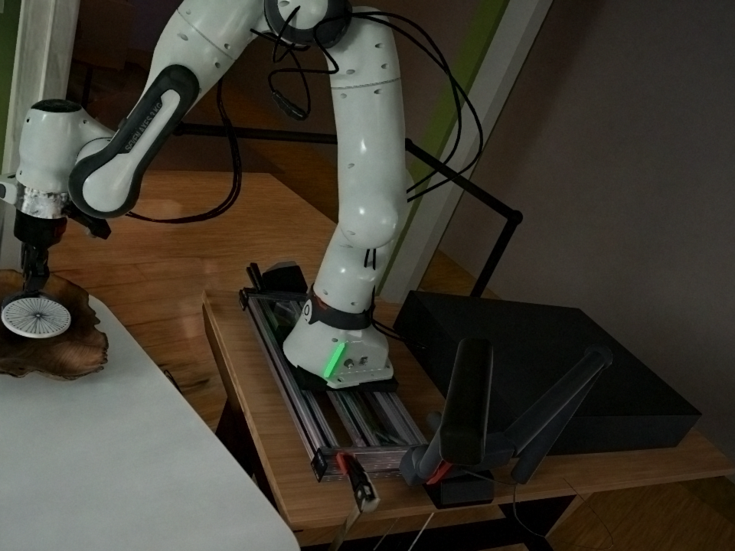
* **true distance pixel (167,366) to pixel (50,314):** 1234 mm
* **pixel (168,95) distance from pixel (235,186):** 238 mm
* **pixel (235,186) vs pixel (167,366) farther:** Pixel (167,366)
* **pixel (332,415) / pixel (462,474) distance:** 442 mm
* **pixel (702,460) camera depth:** 1517 mm
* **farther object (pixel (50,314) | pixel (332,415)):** Pixel (332,415)
